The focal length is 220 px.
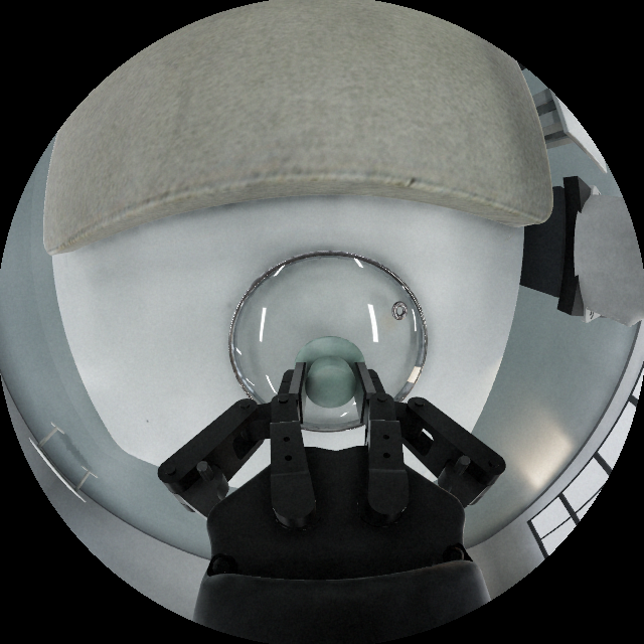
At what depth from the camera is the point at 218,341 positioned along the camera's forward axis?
18.0 cm

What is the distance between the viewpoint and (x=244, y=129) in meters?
0.088

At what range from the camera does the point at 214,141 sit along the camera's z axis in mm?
90

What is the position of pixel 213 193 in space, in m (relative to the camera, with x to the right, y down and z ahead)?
(-0.064, -0.075, 0.107)

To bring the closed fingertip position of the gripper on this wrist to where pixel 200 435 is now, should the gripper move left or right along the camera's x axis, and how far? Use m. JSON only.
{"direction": "left", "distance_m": 0.056}

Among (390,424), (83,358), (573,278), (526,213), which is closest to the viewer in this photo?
(390,424)

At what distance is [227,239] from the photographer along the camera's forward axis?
153 millimetres

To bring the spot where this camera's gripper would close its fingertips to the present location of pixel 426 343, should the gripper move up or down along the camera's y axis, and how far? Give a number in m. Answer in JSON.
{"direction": "up", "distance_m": 0.020}

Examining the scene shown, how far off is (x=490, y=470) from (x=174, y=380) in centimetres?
26.0

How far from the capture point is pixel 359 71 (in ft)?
0.240

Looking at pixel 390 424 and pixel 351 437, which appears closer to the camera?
pixel 390 424

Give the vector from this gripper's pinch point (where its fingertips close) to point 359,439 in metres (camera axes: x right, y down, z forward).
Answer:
(0.035, 0.089, 0.075)

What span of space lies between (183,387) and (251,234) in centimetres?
16.9

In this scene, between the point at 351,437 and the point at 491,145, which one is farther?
the point at 351,437

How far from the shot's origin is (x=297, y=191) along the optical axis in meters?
0.126

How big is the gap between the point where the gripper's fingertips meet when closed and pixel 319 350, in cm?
2.0

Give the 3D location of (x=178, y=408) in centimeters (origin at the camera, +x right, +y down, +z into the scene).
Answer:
(-16.5, 9.9, 20.9)

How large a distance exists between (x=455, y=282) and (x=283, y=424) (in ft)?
0.548

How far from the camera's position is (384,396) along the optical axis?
103 millimetres

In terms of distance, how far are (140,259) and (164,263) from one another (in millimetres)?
32

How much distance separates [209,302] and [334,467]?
0.509ft

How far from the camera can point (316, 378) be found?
12.8 cm

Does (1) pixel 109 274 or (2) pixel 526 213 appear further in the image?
(1) pixel 109 274

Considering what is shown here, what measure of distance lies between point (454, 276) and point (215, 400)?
0.824 ft

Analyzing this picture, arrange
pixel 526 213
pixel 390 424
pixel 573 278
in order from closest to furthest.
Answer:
pixel 390 424
pixel 526 213
pixel 573 278

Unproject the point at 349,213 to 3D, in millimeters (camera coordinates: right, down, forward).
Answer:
(20, -77, 147)

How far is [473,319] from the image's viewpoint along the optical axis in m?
0.173
